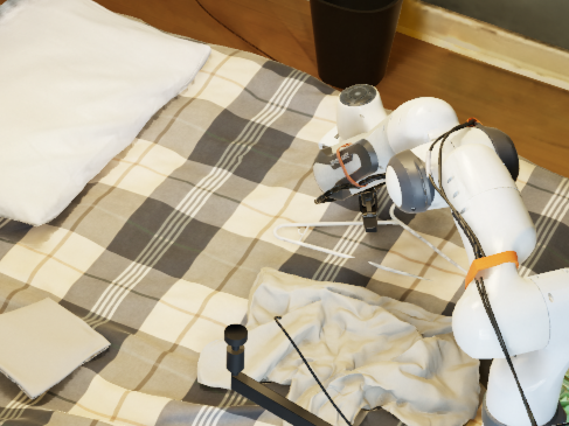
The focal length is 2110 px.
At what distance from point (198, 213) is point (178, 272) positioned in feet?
0.532

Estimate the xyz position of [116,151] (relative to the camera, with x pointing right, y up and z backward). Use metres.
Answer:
(-0.331, 0.122, -4.143)

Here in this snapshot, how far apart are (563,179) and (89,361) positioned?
1048 millimetres

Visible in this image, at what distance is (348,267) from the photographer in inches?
155.40

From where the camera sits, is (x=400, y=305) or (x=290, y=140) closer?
(x=400, y=305)

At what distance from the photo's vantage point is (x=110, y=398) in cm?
368.1

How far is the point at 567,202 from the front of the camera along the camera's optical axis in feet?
13.483

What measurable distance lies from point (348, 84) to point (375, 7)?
0.219m

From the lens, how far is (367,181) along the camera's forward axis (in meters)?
3.646

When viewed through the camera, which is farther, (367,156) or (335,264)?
(335,264)

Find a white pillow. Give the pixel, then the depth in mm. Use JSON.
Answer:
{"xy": [40, 69], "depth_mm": 4214}

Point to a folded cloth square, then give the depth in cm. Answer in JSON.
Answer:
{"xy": [41, 327], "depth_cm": 376.8}

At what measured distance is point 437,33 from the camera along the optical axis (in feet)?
18.247

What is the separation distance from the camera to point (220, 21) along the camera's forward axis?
5.629m

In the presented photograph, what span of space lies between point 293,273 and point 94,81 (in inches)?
23.96

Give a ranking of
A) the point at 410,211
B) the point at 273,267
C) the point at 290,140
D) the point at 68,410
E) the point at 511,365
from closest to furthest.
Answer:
the point at 511,365
the point at 410,211
the point at 68,410
the point at 273,267
the point at 290,140

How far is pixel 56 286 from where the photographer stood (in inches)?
153.40

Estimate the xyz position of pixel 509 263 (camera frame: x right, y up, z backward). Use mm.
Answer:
(338, -75, -3166)

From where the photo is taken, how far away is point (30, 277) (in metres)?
3.906

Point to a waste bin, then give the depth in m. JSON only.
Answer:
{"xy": [370, 12], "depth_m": 5.207}
